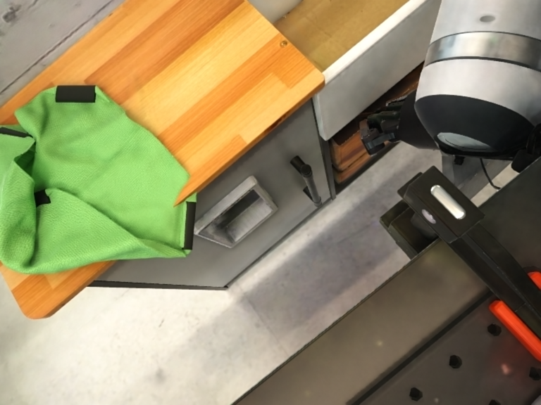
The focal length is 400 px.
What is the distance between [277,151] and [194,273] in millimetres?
289

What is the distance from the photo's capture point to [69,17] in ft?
1.489

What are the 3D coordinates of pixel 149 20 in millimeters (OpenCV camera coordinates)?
(-141, -212, 467)

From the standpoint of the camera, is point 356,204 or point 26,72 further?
point 356,204

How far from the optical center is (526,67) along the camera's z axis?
26.9 centimetres

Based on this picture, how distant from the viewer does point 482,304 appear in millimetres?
204

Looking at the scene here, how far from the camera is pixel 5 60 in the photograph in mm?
446

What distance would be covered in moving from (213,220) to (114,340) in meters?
0.645

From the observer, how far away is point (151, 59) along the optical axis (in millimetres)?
455

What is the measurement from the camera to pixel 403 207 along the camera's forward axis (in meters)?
0.293

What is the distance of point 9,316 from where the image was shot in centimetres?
105.8

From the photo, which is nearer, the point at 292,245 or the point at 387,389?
the point at 387,389

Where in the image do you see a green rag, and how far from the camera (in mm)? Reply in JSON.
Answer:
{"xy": [71, 153], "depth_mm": 432}

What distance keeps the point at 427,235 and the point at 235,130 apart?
0.763ft

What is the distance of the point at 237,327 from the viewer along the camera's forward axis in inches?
36.88

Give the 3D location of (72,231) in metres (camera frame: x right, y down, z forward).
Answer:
(-0.206, 0.030, 0.416)

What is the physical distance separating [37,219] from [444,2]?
0.437m
